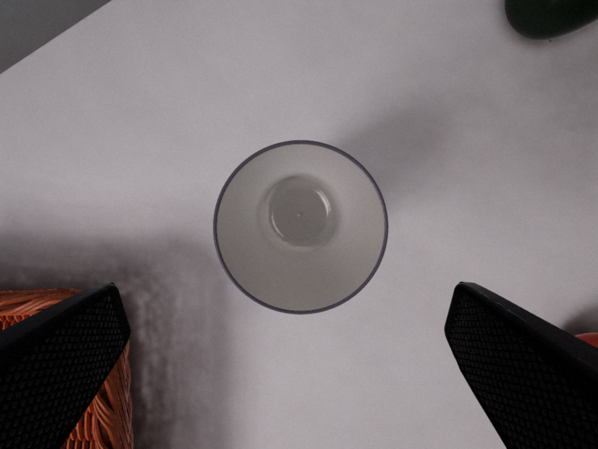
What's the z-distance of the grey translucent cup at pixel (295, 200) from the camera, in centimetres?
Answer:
Its depth is about 19.7 centimetres.
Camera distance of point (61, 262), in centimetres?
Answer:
Roughly 20.5 centimetres.
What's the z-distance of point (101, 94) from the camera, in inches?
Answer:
Roughly 7.6 inches.
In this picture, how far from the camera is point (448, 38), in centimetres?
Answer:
I'd estimate 18.9 centimetres.
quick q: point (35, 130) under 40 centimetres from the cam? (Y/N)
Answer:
Y
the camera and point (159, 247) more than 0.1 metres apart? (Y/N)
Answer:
Y
